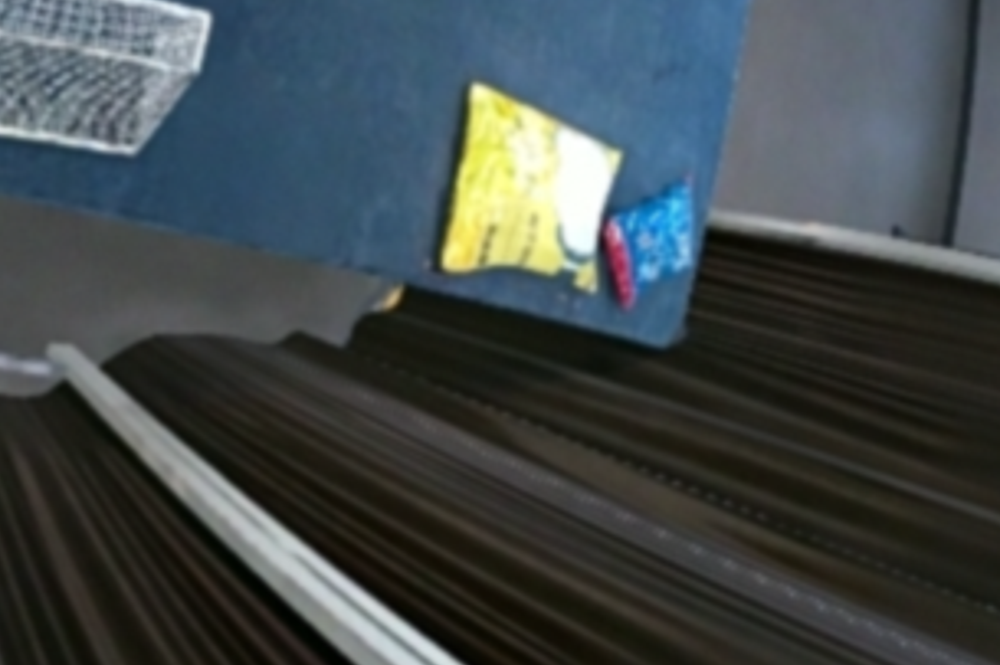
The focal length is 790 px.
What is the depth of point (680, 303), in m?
1.064
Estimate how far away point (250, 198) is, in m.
0.625
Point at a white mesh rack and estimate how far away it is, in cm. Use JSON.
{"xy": [168, 99], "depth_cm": 48.7}
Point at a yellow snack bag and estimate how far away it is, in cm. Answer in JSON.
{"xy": [503, 185], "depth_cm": 74.5}
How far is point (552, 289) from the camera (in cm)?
88.3
